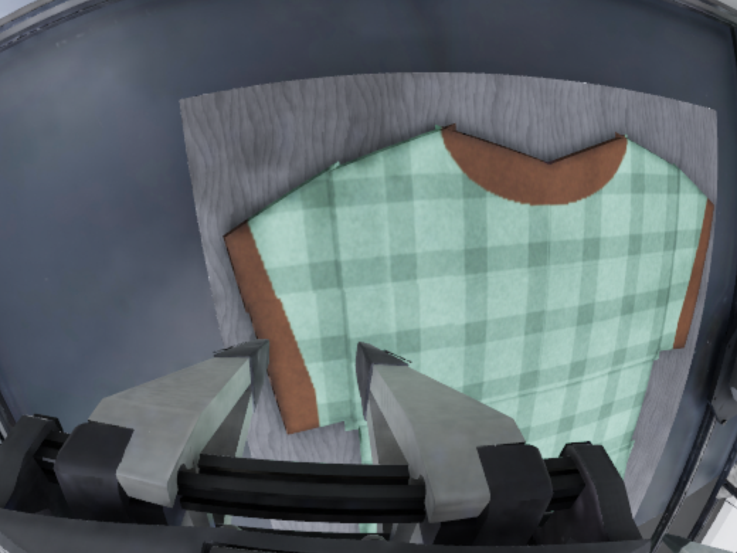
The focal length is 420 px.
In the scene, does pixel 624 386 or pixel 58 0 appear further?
pixel 624 386

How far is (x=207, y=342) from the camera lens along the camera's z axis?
294 millimetres

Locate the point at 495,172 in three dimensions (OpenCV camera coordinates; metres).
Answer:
(0.067, -0.055, 0.210)

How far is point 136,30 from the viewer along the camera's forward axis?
0.735 ft

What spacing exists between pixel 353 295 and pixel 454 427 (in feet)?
0.436

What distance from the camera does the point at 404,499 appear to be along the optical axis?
0.076 m

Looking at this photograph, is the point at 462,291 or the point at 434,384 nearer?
the point at 434,384

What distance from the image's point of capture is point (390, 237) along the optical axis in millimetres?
208

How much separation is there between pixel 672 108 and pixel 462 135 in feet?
0.582

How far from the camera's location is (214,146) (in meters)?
0.183

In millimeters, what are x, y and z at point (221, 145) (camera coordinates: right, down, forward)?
(-68, -63, 184)

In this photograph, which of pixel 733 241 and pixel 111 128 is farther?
pixel 733 241

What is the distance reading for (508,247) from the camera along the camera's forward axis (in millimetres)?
223

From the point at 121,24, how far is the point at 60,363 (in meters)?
0.269

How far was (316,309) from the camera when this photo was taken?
8.27 inches

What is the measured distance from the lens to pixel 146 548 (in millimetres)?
46

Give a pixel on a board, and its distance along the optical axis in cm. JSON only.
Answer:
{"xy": [243, 160], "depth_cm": 18.8}

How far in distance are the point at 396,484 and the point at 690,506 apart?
139.5 cm
